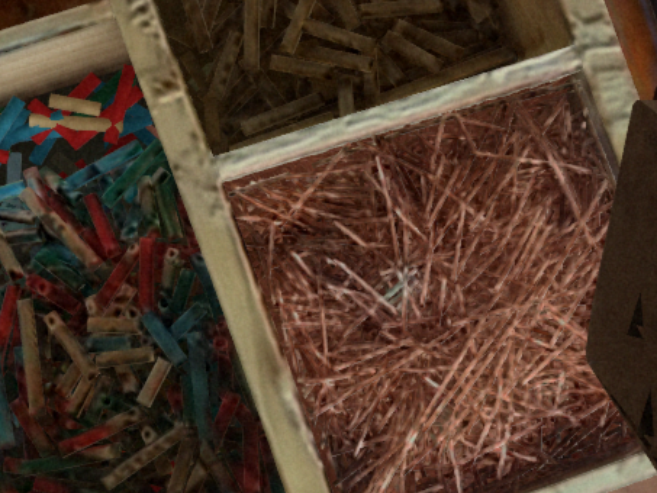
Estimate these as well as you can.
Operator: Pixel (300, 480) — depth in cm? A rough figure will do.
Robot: Approx. 16 centimetres.
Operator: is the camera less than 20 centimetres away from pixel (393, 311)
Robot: Yes.
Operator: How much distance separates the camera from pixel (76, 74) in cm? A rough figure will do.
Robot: Approx. 19 centimetres.
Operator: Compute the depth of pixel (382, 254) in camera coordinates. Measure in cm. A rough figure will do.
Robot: Approx. 16 centimetres.
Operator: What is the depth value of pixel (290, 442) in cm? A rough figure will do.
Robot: Approx. 16 centimetres.
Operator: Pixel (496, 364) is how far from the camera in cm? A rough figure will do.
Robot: Approx. 16 centimetres.
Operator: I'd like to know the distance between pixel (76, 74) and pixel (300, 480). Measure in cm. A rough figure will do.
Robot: Approx. 9 centimetres.
